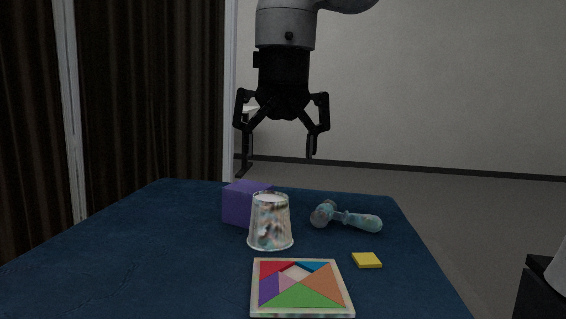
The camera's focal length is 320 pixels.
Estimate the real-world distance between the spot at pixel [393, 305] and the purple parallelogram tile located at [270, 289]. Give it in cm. 15.3 centimeters
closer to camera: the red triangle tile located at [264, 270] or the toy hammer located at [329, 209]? the red triangle tile
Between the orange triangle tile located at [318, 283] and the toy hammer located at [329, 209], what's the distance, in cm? 21.4 centimeters
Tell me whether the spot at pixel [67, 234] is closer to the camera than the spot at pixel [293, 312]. no
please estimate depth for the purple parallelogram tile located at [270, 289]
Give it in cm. 40.2 centimeters
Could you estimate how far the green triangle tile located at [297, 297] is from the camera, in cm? 39.1 centimeters
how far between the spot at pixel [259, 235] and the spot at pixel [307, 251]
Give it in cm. 8.1 centimeters
